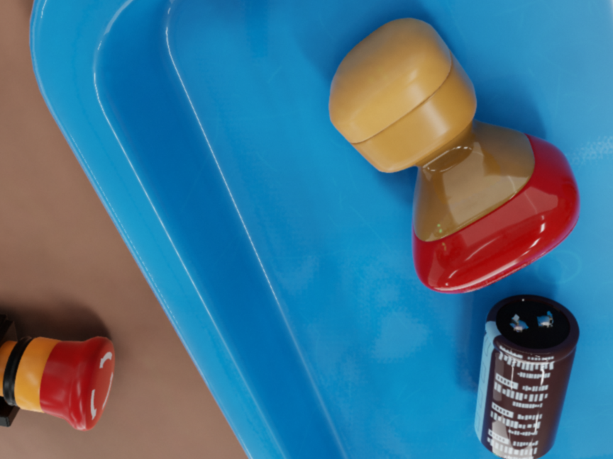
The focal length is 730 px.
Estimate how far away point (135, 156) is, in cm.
20.9
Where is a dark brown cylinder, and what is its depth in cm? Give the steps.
Position in the image: (504, 410)
Edges: (502, 458), (539, 295)
Span in pixels = √((539 - 502)² + (458 - 295)²) = 167 px
Actual span ≈ 6.7 cm
Distance = focal length × actual span / span in pixels = 730 × 6.7 / 167 = 29.3 cm
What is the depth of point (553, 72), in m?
0.218
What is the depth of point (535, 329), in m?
0.259
